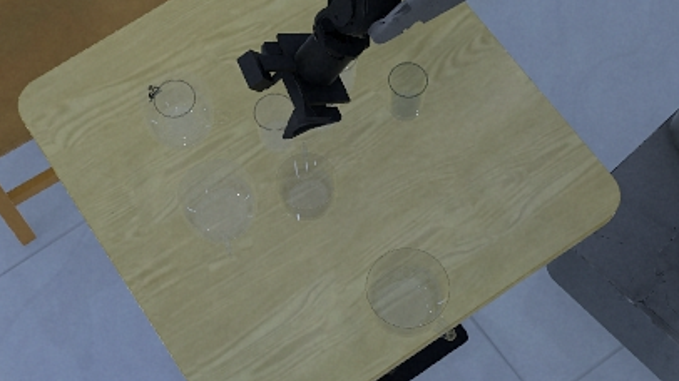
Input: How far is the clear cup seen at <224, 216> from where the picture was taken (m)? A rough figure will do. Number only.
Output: 1.5
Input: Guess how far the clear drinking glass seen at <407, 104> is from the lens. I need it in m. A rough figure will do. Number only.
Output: 1.5
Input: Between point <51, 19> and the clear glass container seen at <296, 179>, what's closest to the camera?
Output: clear glass container seen at <296, 179>
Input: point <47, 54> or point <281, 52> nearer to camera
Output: point <281, 52>
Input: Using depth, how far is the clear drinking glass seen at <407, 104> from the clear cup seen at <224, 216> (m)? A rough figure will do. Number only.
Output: 0.3
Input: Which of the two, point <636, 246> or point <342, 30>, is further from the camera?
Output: point <636, 246>
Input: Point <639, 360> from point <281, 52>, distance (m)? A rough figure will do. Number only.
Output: 1.1
